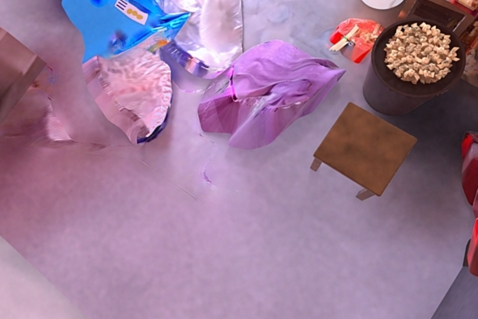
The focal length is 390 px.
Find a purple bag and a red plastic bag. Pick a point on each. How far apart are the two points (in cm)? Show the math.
Purple bag: at (271, 101), depth ≈ 179.6 cm
Red plastic bag: at (365, 42), depth ≈ 192.3 cm
Offset across the image ≈ 58.0 cm
Depth offset = 192.3 − 179.6 = 12.7 cm
Distance = √(offset across the image² + depth offset²) = √(58.0² + 12.7²) = 59.4 cm
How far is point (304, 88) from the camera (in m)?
1.754
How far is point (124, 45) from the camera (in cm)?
203.9
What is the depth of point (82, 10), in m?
2.079
